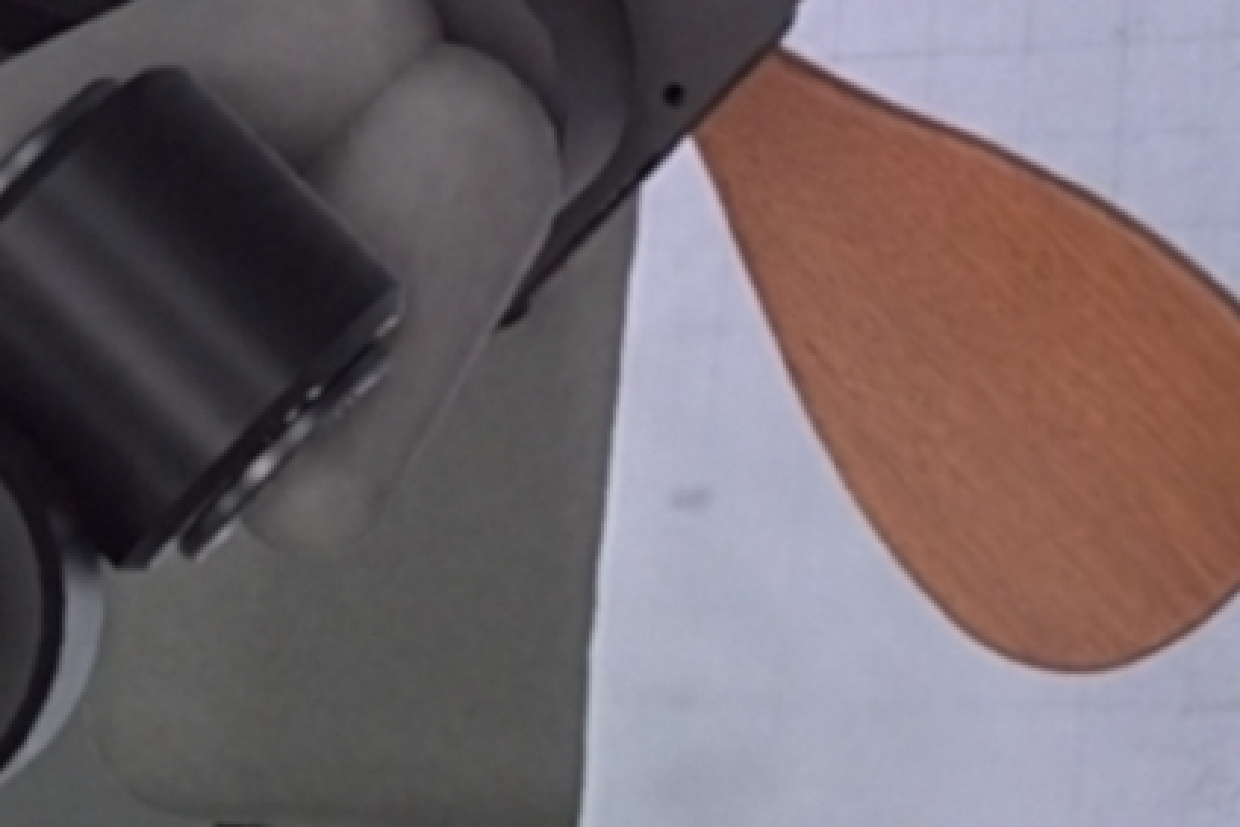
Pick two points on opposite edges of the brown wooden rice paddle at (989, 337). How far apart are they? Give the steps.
Physical size ≈ 6.9 cm
Edges: (845, 482), (1119, 209)
Apparent size = √((1119 - 845)² + (482 - 209)²) = 387 px
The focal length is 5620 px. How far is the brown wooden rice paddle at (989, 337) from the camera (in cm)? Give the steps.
Distance from the camera = focal length · physical size / apparent size = 5620 · 6.9 / 387 = 100.2 cm
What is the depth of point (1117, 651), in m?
0.971
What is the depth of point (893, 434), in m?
0.977
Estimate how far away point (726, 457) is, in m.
1.200
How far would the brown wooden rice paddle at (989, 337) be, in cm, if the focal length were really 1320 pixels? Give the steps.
Distance from the camera = focal length · physical size / apparent size = 1320 · 6.9 / 387 = 23.5 cm
